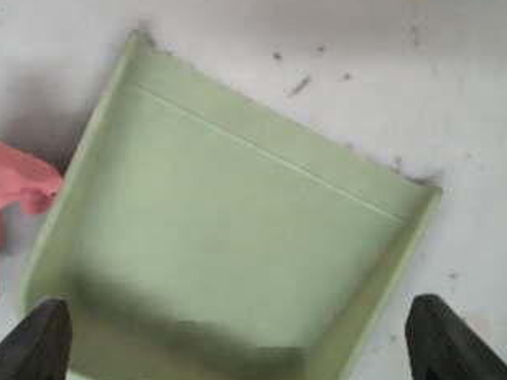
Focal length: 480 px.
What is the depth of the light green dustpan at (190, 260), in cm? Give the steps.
Actual span: about 12.1 cm
Edge pixels: (57, 191), (363, 350)
Span in pixels = sqrt((363 - 57)^2 + (350 - 191)^2) = 345 px
Distance from the camera = focal length * actual span / span in pixels = 480 * 12.1 / 345 = 16.8 cm
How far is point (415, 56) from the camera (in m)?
0.181
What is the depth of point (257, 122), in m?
0.179
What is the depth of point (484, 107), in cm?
18.5
